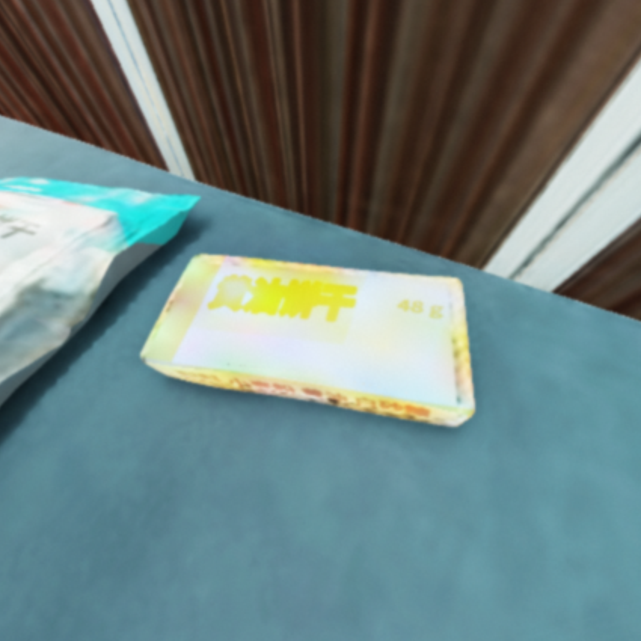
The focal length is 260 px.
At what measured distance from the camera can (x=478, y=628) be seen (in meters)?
0.083

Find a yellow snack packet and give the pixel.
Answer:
(397, 349)

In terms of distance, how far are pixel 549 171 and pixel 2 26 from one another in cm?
56.3

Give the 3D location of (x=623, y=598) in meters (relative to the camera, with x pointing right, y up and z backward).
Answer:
(0.106, -0.099, -0.090)

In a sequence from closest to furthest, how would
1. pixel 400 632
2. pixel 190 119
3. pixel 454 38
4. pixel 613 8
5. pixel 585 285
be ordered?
1. pixel 400 632
2. pixel 613 8
3. pixel 454 38
4. pixel 585 285
5. pixel 190 119

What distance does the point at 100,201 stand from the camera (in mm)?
169

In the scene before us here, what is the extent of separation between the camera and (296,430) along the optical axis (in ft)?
0.388

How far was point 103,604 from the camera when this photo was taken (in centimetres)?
8.2

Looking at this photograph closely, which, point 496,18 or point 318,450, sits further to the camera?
point 496,18

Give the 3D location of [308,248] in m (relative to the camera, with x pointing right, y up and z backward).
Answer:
(-0.011, 0.046, -0.185)

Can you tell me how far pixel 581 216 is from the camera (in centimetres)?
19.7

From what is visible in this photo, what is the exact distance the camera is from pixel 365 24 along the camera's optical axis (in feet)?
0.592

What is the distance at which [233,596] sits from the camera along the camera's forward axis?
0.085m

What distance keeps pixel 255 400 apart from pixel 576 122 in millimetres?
241

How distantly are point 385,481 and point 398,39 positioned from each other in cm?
24.7

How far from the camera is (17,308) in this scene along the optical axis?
0.119 metres

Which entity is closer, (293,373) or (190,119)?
(293,373)

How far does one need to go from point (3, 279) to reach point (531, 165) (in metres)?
0.314
